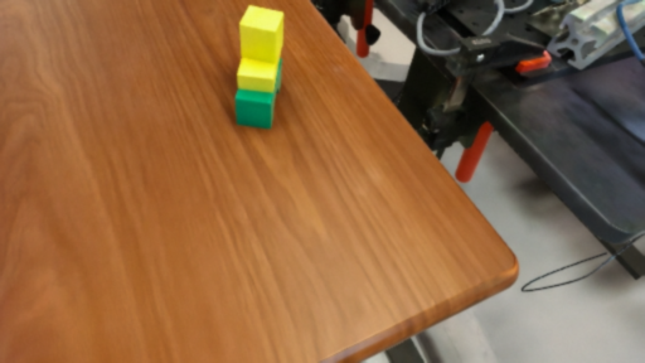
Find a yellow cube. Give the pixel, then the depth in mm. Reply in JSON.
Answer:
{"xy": [265, 39], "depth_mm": 318}

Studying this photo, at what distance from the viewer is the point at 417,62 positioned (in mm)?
576

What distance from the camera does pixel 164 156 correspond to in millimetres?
322

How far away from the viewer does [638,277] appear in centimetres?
116.1

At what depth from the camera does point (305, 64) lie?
0.412 meters

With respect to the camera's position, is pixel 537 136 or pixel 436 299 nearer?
pixel 436 299

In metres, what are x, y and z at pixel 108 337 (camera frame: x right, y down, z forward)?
(-0.123, 0.089, 0.237)

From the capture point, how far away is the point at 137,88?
365 mm

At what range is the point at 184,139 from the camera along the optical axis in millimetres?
335

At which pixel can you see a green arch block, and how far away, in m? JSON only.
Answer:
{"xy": [252, 105], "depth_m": 0.331}

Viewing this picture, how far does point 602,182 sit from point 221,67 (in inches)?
13.47

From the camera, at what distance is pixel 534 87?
387mm

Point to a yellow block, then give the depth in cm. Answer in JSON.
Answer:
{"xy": [248, 76], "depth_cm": 32.3}

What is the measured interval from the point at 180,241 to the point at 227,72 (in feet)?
0.601

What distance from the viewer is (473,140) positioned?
455mm

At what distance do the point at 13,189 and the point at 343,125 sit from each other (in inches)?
9.97

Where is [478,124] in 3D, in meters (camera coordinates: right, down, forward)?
(0.163, -0.060, 0.432)

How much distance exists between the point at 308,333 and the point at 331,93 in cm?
22.4

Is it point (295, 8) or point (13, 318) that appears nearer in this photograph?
point (13, 318)

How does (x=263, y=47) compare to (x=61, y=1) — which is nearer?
(x=263, y=47)
